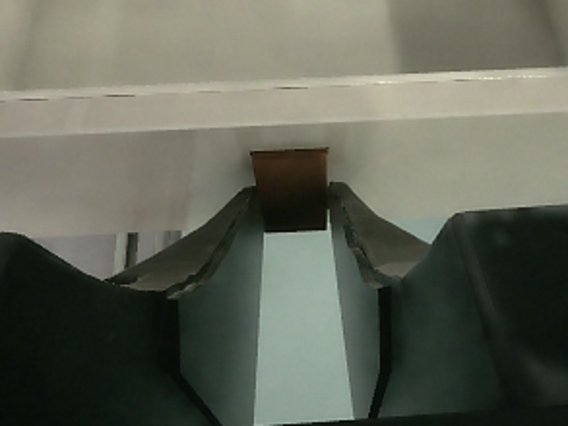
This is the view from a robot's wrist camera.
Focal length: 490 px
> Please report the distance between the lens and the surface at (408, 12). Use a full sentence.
The distance from the camera to the surface at (408, 12) is 209 mm.
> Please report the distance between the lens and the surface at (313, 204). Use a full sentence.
The distance from the camera to the surface at (313, 204) is 142 mm.
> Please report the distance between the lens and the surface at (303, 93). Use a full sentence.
The distance from the camera to the surface at (303, 93) is 120 mm.
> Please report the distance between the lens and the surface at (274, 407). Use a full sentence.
The distance from the camera to the surface at (274, 407) is 314 mm.
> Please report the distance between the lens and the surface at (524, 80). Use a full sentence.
The distance from the camera to the surface at (524, 80) is 118 mm.
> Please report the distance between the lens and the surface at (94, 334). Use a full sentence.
The distance from the camera to the surface at (94, 334) is 44 mm.
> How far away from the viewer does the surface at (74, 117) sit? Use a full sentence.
The distance from the camera to the surface at (74, 117) is 122 mm.
